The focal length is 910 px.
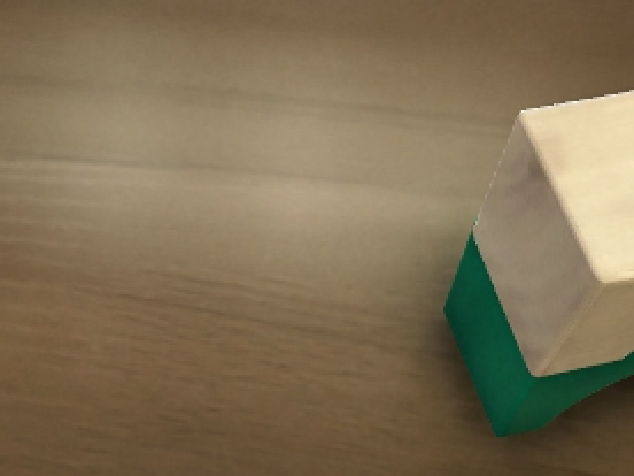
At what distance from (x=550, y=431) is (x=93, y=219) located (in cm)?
10.0

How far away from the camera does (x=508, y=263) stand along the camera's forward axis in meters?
0.140

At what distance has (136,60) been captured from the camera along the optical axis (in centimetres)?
21.6

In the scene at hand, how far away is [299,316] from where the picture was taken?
7.00 inches

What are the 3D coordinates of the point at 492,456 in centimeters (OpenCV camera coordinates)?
(3.2, 4.0, 16.3)

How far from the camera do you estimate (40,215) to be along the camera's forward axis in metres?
0.188

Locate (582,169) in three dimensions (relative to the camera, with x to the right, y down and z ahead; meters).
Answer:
(0.035, -0.009, 0.124)

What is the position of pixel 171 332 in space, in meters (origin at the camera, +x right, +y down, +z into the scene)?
(-0.028, 0.018, 0.174)

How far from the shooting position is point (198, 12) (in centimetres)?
22.7

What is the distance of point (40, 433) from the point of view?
15.9 centimetres

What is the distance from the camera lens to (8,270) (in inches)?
7.08

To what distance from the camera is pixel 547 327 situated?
0.130 m

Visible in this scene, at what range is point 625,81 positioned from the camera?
8.71 inches
